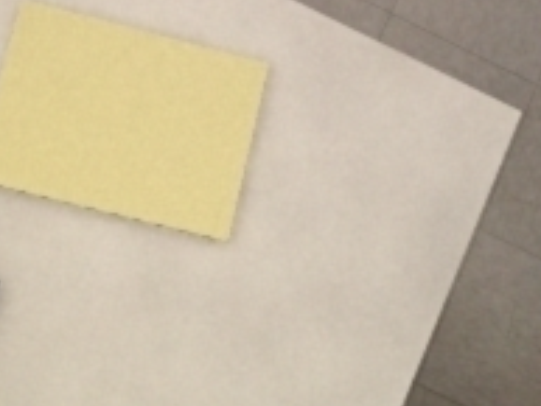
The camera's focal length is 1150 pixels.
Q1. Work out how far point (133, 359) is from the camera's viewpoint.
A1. 121 cm

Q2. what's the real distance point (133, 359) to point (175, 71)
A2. 32 cm

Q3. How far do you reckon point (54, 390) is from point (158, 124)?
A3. 30 cm

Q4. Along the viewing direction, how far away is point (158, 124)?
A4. 126 cm

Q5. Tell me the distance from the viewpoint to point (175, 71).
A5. 128 cm

